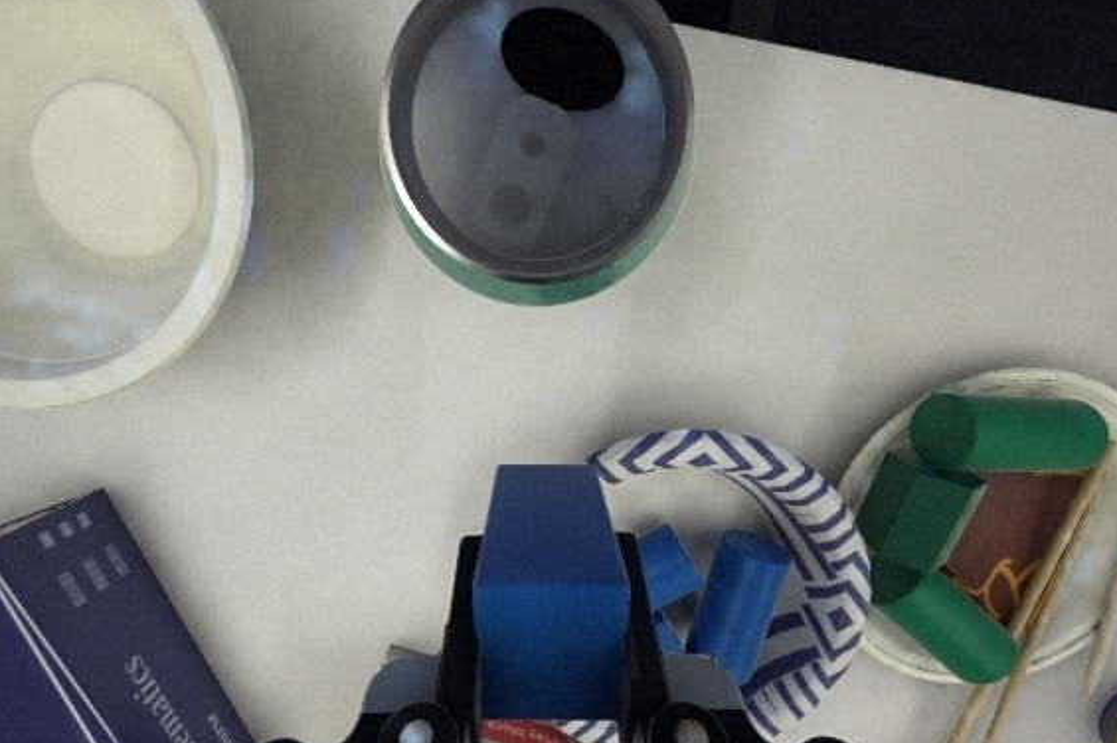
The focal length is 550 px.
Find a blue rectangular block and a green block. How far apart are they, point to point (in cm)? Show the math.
Blue rectangular block: at (532, 664), depth ≈ 10.0 cm
Green block: at (898, 510), depth ≈ 21.0 cm
Gap across the image ≈ 13.9 cm
Depth gap = 21.0 − 10.0 = 11.0 cm
Total distance = √(gap across the image² + depth gap²) = √(13.9² + 11.0²) = 17.7 cm
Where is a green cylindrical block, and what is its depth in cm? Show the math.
Location: (1076, 439)
Edges: (1007, 472), (1010, 395)
Size in pixels = √((1010 − 1007)² + (472 − 395)²) = 77 px
True size ≈ 2.8 cm
Distance = focal length × true size / size in pixels = 550 × 2.8 / 77 = 20.0 cm
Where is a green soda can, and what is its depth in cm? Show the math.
Location: (520, 186)
Edges: (380, 125), (695, 125)
Size in pixels = 695 − 380 = 315 px
True size ≈ 5.6 cm
Distance = focal length × true size / size in pixels = 550 × 5.6 / 315 = 9.8 cm
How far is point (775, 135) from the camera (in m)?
0.210
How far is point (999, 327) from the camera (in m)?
0.227
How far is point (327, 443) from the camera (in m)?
0.239
